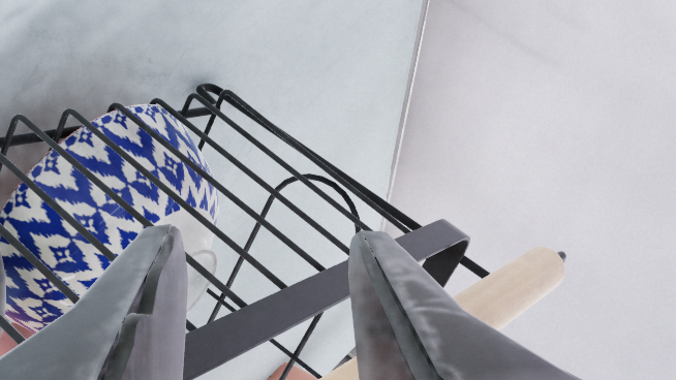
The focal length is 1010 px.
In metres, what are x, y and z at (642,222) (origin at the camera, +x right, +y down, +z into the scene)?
(0.211, 0.023, 0.715)

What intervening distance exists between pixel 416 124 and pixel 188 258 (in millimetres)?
517

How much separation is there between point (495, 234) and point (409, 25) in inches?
9.69

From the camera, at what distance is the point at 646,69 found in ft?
2.049

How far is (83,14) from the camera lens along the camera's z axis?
40.0 cm

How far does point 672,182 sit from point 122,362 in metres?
0.623

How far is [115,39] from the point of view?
42.7cm

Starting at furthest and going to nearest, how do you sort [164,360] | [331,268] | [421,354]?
[331,268]
[164,360]
[421,354]

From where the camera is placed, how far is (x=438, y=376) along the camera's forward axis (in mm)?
90

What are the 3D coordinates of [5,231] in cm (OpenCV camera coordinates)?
(-10.0, 1.2, 29.8)

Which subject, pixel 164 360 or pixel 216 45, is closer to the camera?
pixel 164 360

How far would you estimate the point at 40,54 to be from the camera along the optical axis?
0.394 m

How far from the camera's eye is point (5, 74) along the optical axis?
15.13 inches

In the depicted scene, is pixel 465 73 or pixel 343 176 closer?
pixel 343 176

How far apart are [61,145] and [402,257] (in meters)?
0.286

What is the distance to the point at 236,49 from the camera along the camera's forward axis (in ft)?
1.681

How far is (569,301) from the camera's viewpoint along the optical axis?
0.839 metres

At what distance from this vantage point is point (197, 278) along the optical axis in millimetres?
442

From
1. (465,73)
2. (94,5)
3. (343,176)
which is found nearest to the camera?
(94,5)

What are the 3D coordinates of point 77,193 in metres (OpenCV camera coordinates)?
(-0.101, 0.001, 0.386)

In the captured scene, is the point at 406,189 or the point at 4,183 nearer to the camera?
the point at 4,183

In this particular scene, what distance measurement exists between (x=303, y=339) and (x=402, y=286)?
404mm

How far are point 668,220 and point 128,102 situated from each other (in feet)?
1.310
